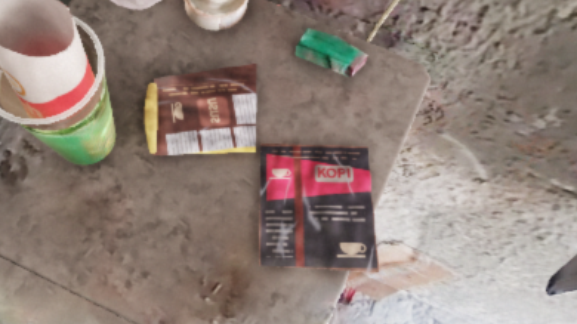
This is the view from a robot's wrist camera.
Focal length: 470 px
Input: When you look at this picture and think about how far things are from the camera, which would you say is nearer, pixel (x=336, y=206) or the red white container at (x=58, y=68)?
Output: the red white container at (x=58, y=68)
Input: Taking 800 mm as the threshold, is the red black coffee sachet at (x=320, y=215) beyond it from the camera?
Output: no
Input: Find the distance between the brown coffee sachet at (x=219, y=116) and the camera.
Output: 376 mm
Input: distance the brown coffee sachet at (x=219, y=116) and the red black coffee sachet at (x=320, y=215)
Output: 111 mm
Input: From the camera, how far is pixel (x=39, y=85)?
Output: 240 mm
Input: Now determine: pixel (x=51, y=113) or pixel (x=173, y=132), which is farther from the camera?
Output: pixel (x=173, y=132)
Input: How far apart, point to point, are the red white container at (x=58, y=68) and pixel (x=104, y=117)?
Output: 75 mm
